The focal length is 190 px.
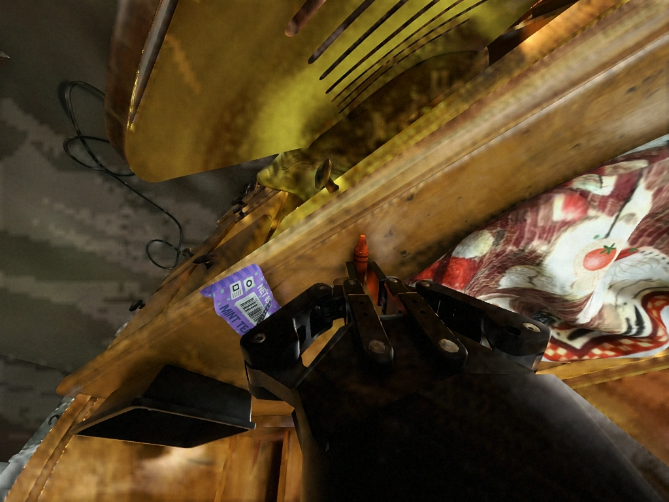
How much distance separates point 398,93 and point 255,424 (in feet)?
1.943

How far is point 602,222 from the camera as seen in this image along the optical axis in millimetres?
116

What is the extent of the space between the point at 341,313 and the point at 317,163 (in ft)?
1.138

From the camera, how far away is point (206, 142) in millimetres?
124

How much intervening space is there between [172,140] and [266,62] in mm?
64

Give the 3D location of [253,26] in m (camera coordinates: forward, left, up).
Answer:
(0.079, 0.033, 0.092)

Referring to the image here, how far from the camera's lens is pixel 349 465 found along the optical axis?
0.034 meters

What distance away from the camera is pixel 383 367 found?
0.064 m

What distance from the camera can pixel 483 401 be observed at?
0.105ft

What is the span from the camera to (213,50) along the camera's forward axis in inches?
3.06

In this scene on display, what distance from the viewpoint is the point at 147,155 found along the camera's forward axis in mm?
95

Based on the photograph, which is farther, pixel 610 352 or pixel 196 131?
pixel 610 352

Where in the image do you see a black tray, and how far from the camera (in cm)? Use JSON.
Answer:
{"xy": [185, 408], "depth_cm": 23.6}

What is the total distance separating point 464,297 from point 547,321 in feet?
0.689

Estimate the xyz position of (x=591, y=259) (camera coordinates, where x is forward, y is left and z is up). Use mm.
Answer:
(122, -162, -6)

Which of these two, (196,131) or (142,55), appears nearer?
(142,55)

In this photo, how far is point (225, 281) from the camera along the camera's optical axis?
0.157 meters

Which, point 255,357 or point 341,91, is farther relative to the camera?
point 341,91
